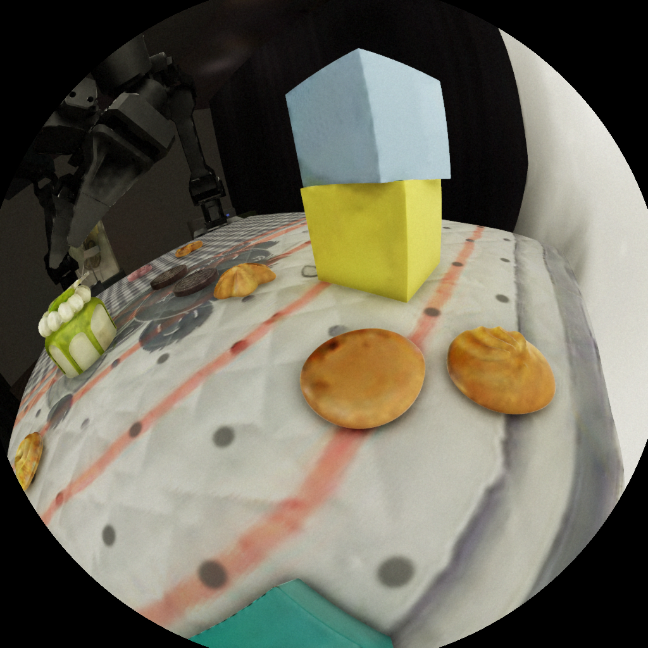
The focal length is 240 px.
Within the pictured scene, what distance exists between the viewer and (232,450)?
0.06m

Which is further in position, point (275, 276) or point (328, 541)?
point (275, 276)

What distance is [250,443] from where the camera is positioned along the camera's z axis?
6.5 centimetres

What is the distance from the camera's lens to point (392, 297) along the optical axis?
117 millimetres

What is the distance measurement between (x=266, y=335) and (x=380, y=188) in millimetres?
84

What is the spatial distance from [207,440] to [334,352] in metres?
0.06

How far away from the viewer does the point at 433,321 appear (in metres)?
0.10

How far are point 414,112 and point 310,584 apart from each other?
16.3cm

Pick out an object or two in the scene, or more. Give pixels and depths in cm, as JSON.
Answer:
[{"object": "blue cube", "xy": [385, 121], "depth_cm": 6.5}, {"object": "orange swirl cookie", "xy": [507, 373], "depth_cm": 5.6}, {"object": "yellow cube", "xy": [393, 226], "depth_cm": 9.3}, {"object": "green cake", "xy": [80, 339], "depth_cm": 10.3}, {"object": "dark chocolate sandwich cookie", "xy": [169, 275], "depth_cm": 20.7}, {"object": "orange brown cookie", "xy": [338, 392], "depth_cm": 7.0}]

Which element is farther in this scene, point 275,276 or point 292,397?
point 275,276

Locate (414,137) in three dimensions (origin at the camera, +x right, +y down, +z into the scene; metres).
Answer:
(0.040, -0.082, 0.075)

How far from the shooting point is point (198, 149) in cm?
39.1

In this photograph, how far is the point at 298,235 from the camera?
0.813 ft

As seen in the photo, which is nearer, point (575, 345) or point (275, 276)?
point (575, 345)

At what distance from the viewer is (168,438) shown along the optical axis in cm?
6.8

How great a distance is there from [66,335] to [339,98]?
0.21 meters

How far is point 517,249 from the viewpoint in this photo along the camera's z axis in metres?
0.15

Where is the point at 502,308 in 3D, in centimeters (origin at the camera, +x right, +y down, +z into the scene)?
(9.0, -0.8, 9.6)
